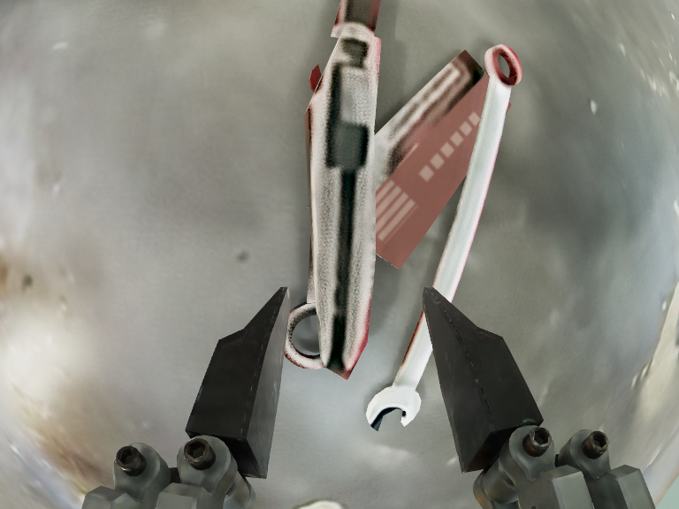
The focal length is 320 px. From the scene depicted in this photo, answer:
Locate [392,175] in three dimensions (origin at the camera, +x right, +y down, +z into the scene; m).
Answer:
(0.023, -0.034, 0.136)

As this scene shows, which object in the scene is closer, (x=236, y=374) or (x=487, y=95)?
(x=236, y=374)

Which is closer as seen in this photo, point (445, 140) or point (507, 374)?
point (507, 374)

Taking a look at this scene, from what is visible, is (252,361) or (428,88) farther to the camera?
(428,88)

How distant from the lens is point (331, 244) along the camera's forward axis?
0.116 metres

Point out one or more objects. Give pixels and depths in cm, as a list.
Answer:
- grey utility knife (356,60): 10.7 cm
- large silver combination wrench (476,189): 14.3 cm

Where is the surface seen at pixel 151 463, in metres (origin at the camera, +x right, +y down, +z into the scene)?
(-0.033, 0.036, 0.041)

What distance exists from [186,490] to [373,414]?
136 millimetres

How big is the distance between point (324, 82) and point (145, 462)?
0.121m

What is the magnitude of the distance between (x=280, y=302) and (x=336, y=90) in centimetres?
7.7

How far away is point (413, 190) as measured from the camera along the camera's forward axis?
0.139 meters

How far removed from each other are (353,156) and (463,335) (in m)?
0.072

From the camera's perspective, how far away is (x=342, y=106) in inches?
4.28

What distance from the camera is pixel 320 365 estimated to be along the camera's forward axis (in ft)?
0.456

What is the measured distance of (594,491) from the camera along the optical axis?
0.032 meters

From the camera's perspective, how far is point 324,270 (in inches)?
4.61

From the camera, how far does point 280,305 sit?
0.295ft

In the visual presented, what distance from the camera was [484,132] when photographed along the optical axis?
0.137 m
